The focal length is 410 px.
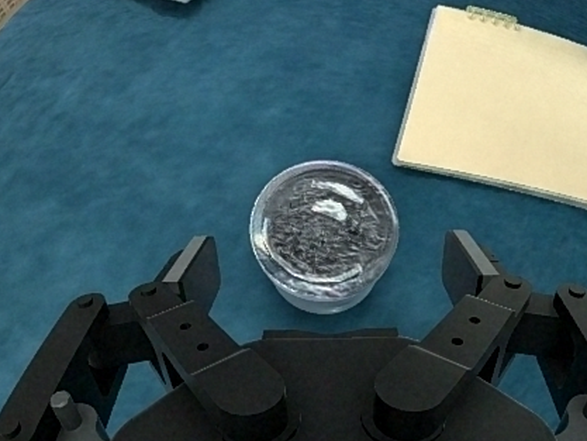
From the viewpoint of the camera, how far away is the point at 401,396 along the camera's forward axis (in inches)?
2.25

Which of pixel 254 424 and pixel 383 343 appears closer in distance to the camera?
pixel 254 424

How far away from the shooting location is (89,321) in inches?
3.76

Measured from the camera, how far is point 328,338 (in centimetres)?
8.7

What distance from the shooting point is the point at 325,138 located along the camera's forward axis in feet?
0.742

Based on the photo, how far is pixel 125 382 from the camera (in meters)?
0.179

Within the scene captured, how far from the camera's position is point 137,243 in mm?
208

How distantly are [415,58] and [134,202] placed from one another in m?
0.196

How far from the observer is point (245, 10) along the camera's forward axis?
28.0cm

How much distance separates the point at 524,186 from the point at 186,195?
18.7 cm

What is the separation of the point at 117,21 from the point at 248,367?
0.325 metres

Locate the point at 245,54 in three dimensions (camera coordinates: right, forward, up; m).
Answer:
(-0.033, 0.259, 0.111)

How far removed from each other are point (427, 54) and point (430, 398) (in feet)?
0.780

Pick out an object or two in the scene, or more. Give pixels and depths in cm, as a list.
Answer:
- yellow notebook (506, 127): 21.5 cm

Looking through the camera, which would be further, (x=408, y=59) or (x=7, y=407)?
(x=408, y=59)

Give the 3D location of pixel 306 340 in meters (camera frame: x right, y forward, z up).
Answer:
(0.003, 0.086, -0.026)

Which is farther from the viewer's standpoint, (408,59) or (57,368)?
(408,59)

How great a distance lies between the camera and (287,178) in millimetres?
166
